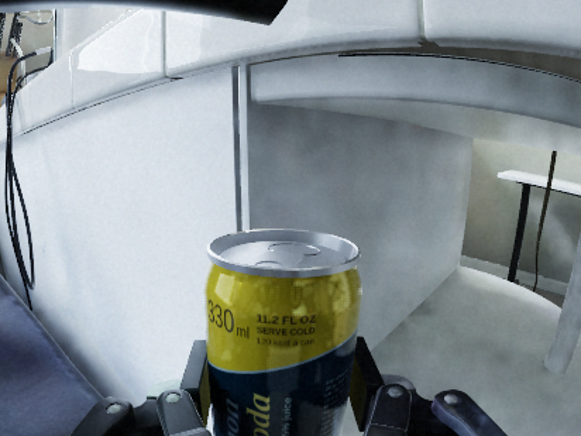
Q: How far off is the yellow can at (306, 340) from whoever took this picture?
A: About 11 centimeters.
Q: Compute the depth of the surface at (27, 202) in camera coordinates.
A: About 54 centimeters.
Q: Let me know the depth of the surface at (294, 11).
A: About 16 centimeters.
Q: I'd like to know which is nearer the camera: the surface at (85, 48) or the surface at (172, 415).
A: The surface at (172, 415).
